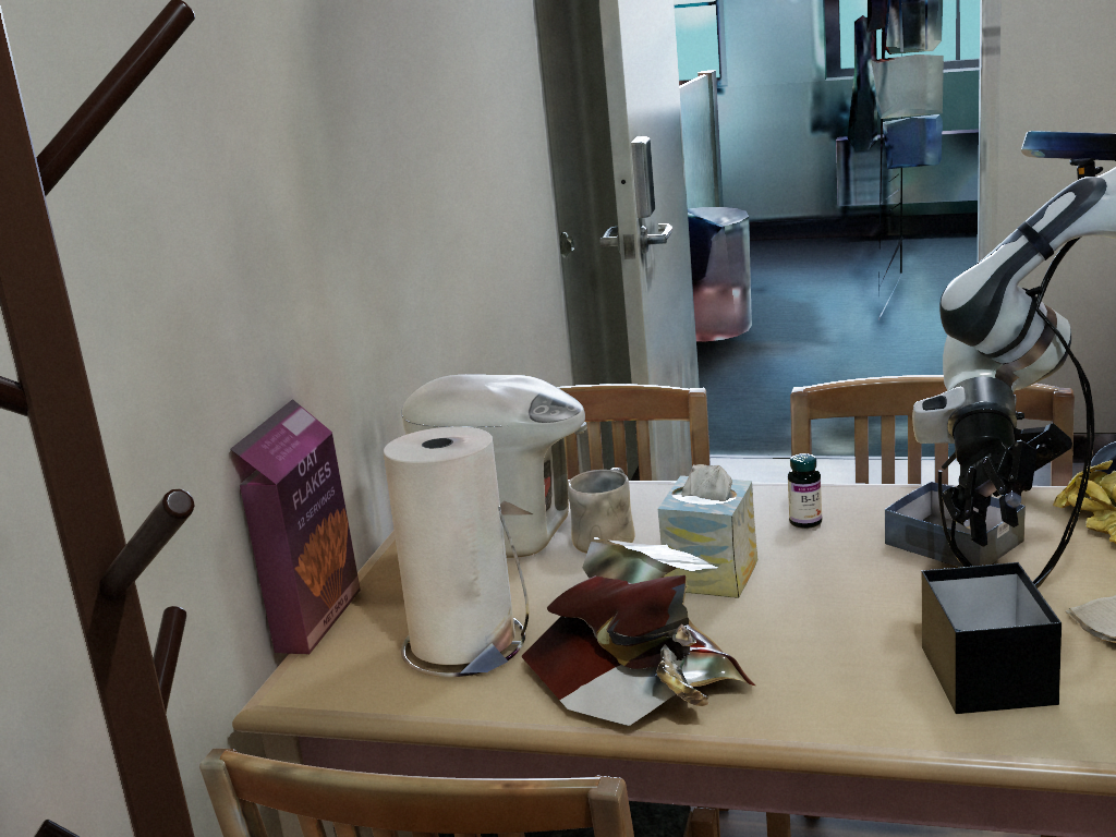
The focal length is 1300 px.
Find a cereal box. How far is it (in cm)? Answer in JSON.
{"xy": [282, 516], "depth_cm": 171.9}
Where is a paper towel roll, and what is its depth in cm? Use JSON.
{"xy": [435, 514], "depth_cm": 164.4}
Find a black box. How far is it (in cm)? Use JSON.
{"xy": [1007, 639], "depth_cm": 147.6}
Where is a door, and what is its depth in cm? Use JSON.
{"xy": [662, 351], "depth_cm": 342.8}
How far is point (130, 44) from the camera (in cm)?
149.5
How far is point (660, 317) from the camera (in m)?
3.421
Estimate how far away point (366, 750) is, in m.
1.668
